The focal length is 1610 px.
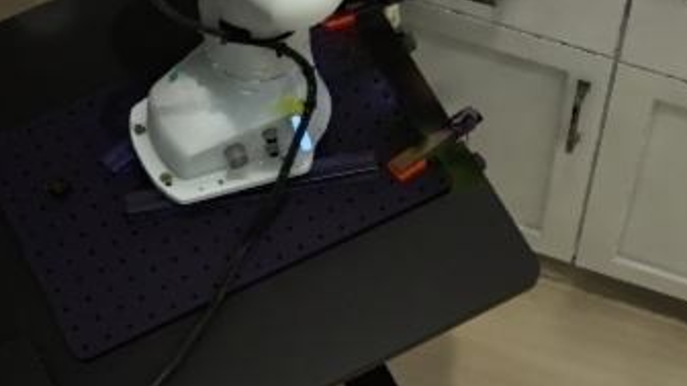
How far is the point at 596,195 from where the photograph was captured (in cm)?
237.6

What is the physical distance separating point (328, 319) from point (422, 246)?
13.6 centimetres

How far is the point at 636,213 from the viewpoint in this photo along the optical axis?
2.397 meters

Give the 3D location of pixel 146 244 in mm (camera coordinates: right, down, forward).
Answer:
(-216, 56, 1786)

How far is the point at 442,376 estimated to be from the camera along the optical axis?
2622mm

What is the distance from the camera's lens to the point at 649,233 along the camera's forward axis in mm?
2435

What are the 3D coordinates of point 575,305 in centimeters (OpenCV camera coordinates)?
(38.7, 18.8, 267.7)

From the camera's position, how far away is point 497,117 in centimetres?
231.7

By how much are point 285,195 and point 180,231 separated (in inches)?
4.80

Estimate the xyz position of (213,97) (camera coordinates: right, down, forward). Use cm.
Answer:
(-13.6, -10.1, 170.7)

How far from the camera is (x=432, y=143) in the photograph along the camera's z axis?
71.26 inches

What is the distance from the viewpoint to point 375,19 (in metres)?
1.937

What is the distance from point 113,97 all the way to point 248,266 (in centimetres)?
27.4

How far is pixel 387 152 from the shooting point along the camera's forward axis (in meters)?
1.834

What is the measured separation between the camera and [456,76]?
226.6 cm

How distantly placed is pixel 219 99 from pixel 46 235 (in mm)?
261
